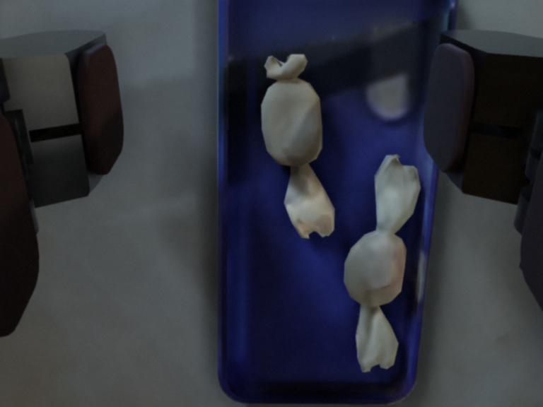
The surface at (282, 283) is farther from the camera than the surface at (300, 107) by 1.2 inches.
For the surface at (282, 343) versus the surface at (282, 87), the deeper object is the surface at (282, 343).
Judging by eye, the wrapped white candy located at (288, 131) is 6.7 inches from the camera.
The surface at (279, 270) sits 7.7 inches from the camera.
The Euclidean distance from the wrapped white candy located at (288, 131) to the surface at (236, 71) measures 1.1 inches.
The z-distance from the camera to the surface at (236, 71) is 6.9 inches.
